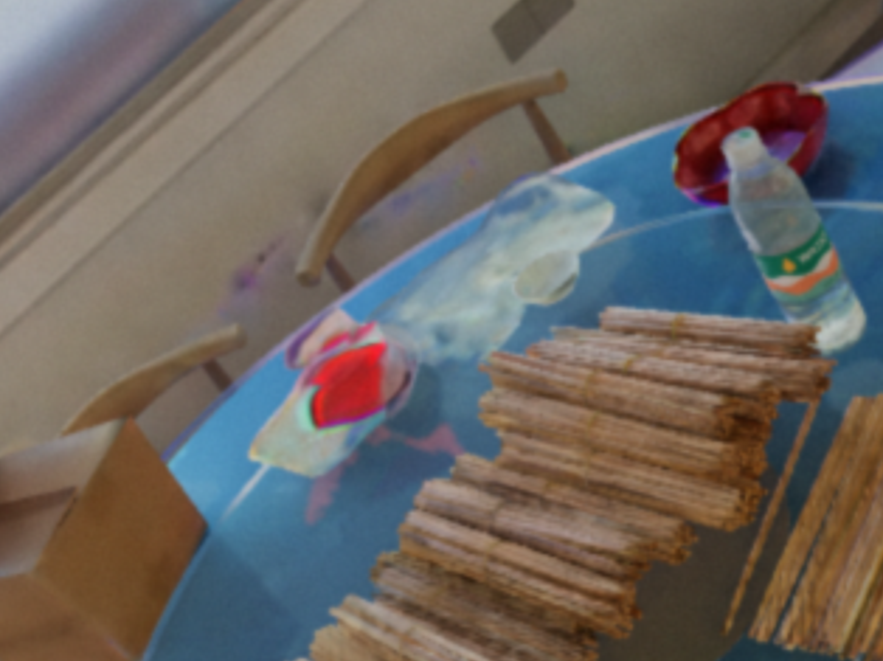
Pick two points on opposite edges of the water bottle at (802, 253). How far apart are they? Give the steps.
Real size ≈ 6.3 cm
Edges: (762, 274), (829, 241)
Apparent size = sqrt((829 - 762)^2 + (274 - 241)^2) = 75 px
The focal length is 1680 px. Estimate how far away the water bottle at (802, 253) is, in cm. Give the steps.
Depth = focal length * real size / apparent size = 1680 * 6.3 / 75 = 141.1 cm
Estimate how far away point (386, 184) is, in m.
2.519
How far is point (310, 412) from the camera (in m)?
1.860
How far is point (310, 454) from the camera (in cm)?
186.2
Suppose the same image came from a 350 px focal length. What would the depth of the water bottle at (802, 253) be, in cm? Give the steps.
Depth = focal length * real size / apparent size = 350 * 6.3 / 75 = 29.4 cm
